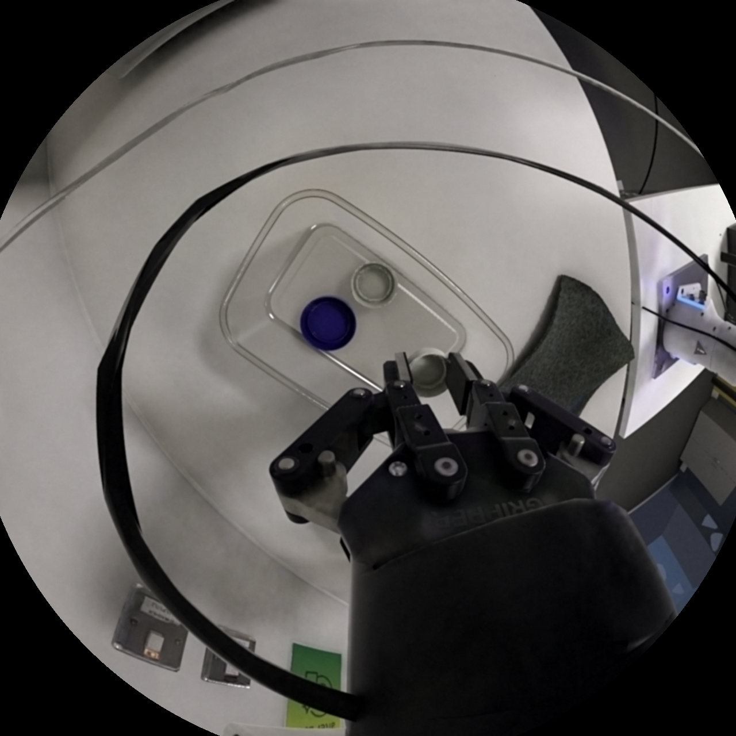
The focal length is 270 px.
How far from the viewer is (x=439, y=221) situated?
174 millimetres

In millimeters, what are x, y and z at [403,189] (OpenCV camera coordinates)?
(25, -126, 164)

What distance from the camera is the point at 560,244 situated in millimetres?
176

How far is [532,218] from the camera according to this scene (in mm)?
169

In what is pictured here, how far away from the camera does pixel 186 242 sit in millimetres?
173

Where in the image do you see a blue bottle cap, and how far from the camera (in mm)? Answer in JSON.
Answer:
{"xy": [336, 322], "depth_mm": 203}

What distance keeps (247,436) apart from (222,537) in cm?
19.3

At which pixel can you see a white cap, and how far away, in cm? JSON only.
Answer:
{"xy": [368, 288], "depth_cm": 19.2}

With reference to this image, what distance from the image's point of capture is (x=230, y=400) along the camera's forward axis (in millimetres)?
237

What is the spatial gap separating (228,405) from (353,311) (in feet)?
0.500

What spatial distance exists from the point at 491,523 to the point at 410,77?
258 millimetres

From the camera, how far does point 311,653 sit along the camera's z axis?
0.984 ft

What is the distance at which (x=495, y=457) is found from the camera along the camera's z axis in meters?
0.080

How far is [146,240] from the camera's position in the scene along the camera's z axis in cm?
16.7

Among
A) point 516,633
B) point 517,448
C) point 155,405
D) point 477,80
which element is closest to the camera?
point 516,633

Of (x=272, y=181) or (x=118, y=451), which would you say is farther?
(x=272, y=181)

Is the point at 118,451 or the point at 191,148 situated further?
the point at 191,148

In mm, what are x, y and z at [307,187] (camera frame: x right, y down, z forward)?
(-43, -128, 162)

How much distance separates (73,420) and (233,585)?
11.59 inches
